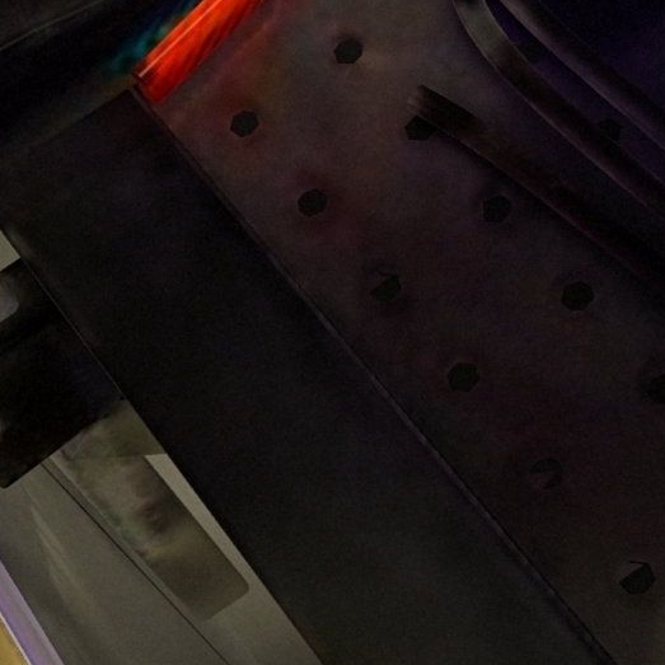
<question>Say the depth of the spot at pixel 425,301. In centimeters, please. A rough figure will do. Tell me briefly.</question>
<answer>The spot at pixel 425,301 sits about 39 centimeters away.</answer>
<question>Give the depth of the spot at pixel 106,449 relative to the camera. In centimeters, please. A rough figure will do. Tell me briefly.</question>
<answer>It's about 52 centimeters away.</answer>
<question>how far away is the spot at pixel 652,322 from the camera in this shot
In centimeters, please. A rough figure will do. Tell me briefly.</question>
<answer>Somewhere near 38 centimeters.</answer>
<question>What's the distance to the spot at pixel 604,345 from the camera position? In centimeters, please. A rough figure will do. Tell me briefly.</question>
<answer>It's roughly 38 centimeters from the lens.</answer>
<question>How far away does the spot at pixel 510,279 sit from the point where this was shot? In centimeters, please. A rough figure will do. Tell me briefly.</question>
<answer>About 39 centimeters.</answer>
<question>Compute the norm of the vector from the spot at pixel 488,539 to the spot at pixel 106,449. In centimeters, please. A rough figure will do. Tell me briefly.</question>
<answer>They're about 16 centimeters apart.</answer>
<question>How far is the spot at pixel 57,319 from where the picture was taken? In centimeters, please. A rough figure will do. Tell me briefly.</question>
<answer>Around 47 centimeters.</answer>
